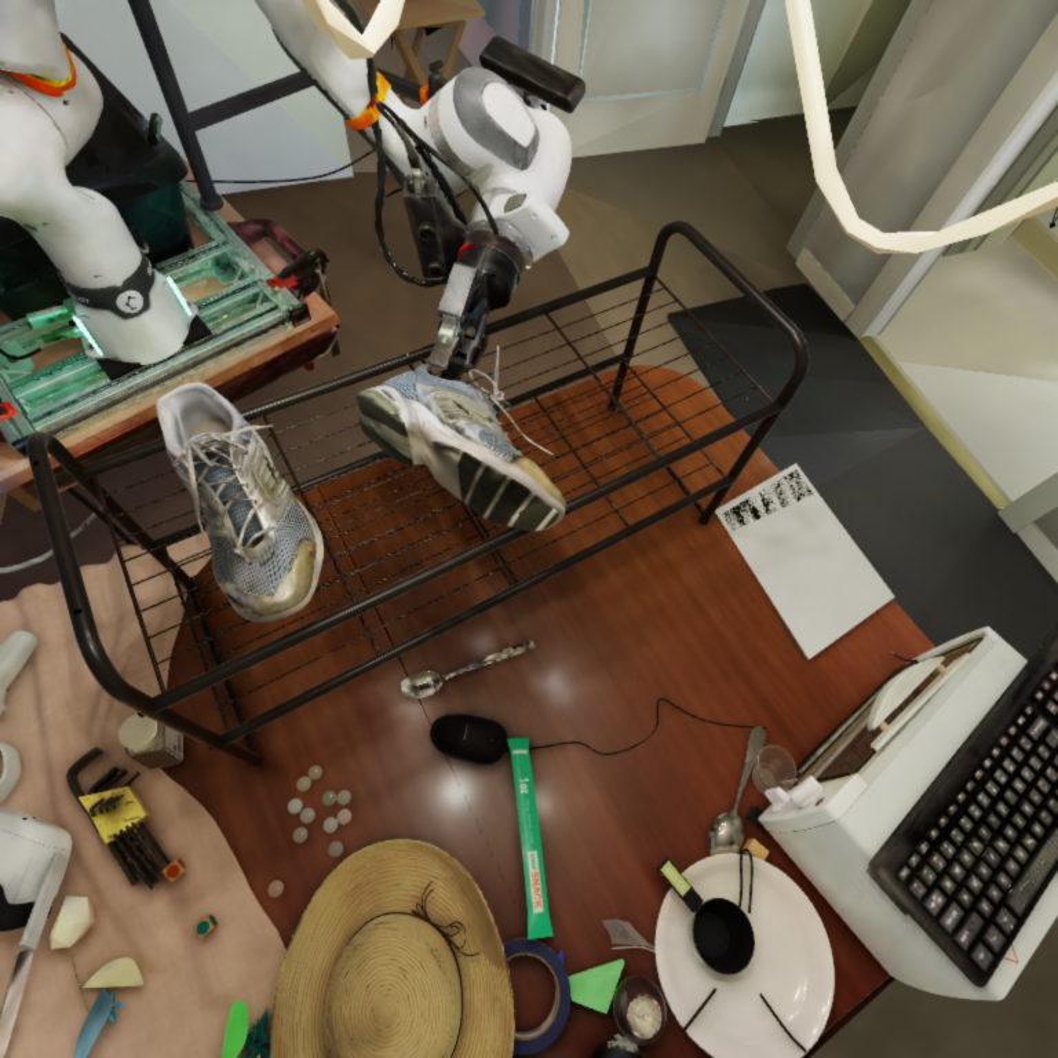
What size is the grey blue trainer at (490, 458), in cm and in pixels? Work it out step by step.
Actual size ≈ 24.8 cm
Opposite edges: (379, 385), (565, 508)
Apparent size = √((565 − 379)² + (508 − 385)²) = 223 px
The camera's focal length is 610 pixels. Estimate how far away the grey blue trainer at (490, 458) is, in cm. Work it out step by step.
Distance = focal length × actual size / apparent size = 610 × 24.8 / 223 = 67.8 cm
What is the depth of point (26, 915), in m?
0.68
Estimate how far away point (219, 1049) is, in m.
0.69
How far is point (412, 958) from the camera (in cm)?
64.1
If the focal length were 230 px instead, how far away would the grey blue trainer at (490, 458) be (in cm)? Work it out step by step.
Distance = focal length × actual size / apparent size = 230 × 24.8 / 223 = 25.6 cm
